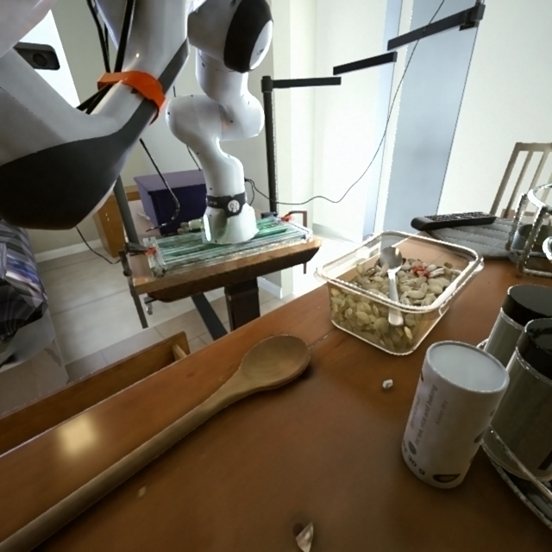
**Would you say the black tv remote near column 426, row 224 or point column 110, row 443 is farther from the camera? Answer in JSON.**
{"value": "black tv remote near column 426, row 224"}

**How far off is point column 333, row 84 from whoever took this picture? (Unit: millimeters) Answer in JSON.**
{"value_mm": 976}

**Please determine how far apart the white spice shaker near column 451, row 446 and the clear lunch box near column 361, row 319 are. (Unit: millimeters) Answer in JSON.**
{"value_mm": 144}

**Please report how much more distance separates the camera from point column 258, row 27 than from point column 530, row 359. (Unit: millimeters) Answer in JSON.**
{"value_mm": 257}

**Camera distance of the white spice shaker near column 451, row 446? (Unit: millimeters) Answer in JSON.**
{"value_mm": 163}

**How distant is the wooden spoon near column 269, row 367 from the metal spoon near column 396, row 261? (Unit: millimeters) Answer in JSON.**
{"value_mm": 234}

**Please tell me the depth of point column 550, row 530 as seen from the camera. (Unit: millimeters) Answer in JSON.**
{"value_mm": 163}

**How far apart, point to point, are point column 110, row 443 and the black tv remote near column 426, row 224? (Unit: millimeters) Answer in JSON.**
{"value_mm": 606}

